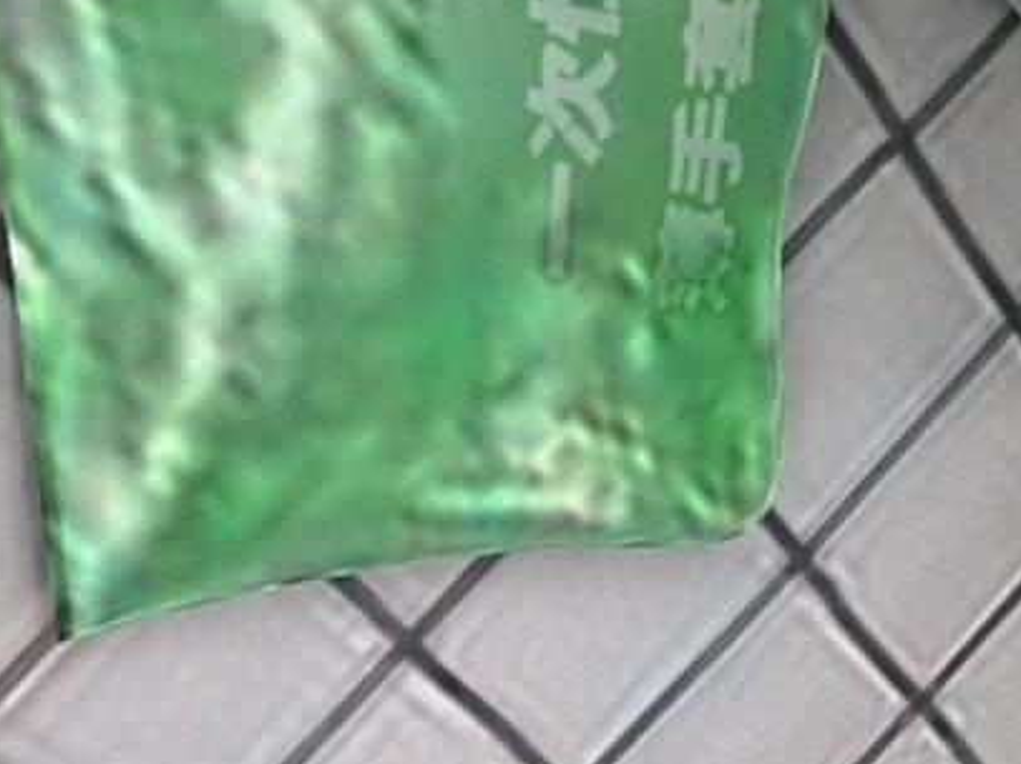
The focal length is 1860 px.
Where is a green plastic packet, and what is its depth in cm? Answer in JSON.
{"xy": [202, 8], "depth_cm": 19.6}
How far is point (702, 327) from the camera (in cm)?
23.1
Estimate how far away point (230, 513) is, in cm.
21.3
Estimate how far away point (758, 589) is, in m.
0.267
